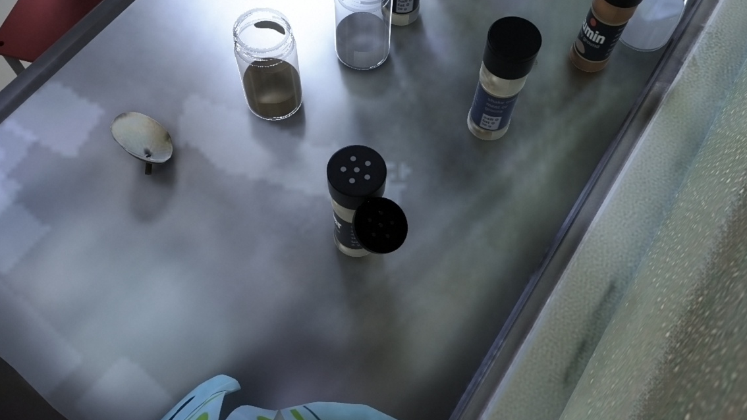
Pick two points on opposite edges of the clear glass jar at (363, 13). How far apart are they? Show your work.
True size ≈ 5.0 cm
Opposite edges: (333, 13), (391, 13)
Size in pixels = 391 - 333 = 58 px
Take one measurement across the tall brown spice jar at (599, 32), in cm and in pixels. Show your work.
True size ≈ 3.5 cm
Opposite edges: (582, 25), (617, 40)
Size in pixels = √((617 - 582)² + (40 - 25)²) = 38 px
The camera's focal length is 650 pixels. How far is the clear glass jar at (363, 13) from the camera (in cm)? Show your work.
Distance from the camera = focal length · true size / size in pixels = 650 · 5.0 / 58 = 56.0 cm
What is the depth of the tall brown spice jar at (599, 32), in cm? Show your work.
Distance from the camera = focal length · true size / size in pixels = 650 · 3.5 / 38 = 59.9 cm
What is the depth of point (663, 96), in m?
0.571
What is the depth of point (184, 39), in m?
0.619
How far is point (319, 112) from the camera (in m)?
0.593
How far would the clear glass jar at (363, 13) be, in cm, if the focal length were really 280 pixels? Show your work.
Distance from the camera = focal length · true size / size in pixels = 280 · 5.0 / 58 = 24.1 cm
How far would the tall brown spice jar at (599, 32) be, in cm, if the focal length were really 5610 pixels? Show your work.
Distance from the camera = focal length · true size / size in pixels = 5610 · 3.5 / 38 = 516.7 cm
